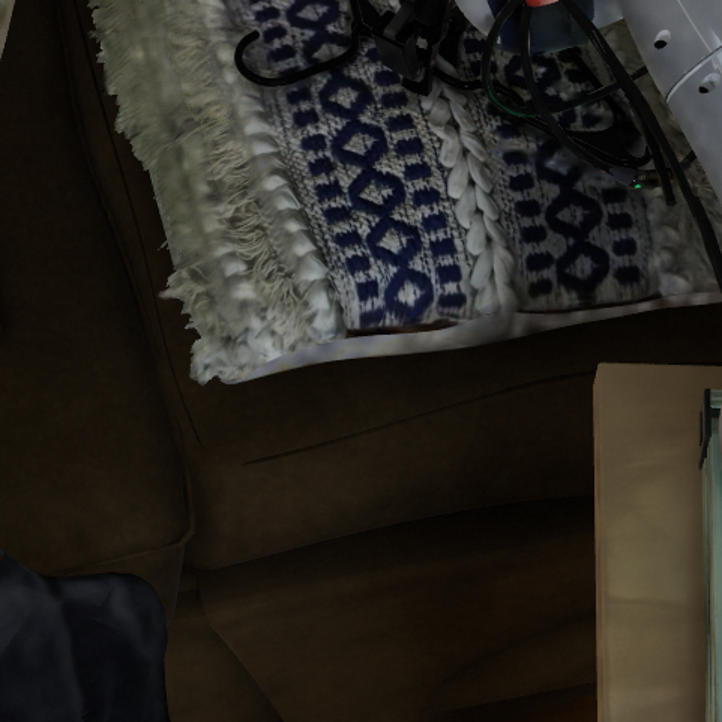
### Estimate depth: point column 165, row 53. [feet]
Maybe 8.7 ft.

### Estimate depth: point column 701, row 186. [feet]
Maybe 8.4 ft.

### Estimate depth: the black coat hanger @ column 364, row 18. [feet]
Maybe 8.6 ft.

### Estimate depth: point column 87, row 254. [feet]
Maybe 8.8 ft.

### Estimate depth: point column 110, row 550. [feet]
Maybe 8.4 ft.

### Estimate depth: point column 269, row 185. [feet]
Maybe 8.3 ft.

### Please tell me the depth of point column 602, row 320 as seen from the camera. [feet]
I'd say 8.6 ft.

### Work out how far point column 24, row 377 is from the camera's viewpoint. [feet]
Point column 24, row 377 sits about 8.5 ft away.

